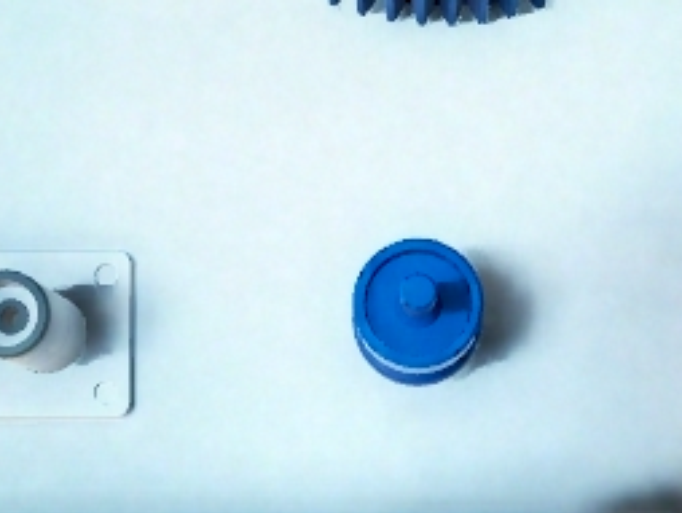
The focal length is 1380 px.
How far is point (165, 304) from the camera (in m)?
0.146
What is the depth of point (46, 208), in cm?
14.6
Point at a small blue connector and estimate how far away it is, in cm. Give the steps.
Location: (404, 337)
Edge pixels: (352, 312), (482, 312)
Span in pixels = 482 - 352 = 130 px
Real span: about 1.2 cm
Depth = focal length * real span / span in pixels = 1380 * 1.2 / 130 = 12.7 cm
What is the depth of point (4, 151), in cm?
14.7
